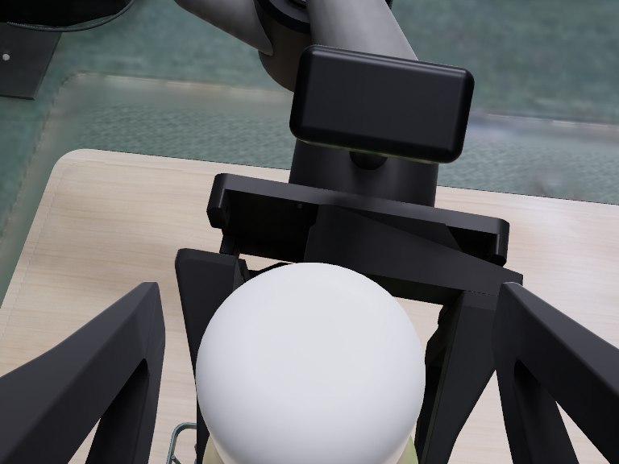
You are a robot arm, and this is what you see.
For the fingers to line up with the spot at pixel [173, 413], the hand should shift 10 cm left.
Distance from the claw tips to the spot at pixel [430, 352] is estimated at 14 cm.
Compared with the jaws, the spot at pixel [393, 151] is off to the right.
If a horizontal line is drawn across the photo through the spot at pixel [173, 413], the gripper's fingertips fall above it.
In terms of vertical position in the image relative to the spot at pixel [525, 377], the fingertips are further up.
